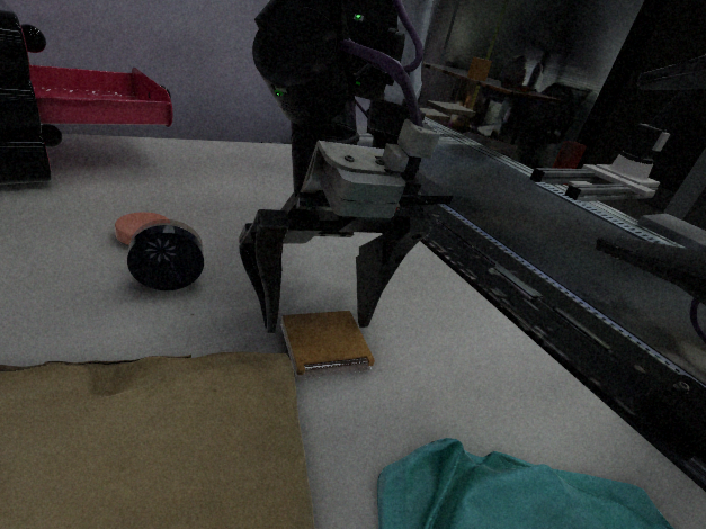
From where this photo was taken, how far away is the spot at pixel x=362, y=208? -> It's 24.0 cm away.
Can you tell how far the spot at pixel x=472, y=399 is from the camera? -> Somewhere near 34.6 cm.
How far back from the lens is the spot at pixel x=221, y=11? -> It's roughly 75.3 cm from the lens.
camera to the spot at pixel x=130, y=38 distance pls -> 71.0 cm, roughly.
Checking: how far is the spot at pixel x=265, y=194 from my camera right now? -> I'd estimate 61.8 cm.
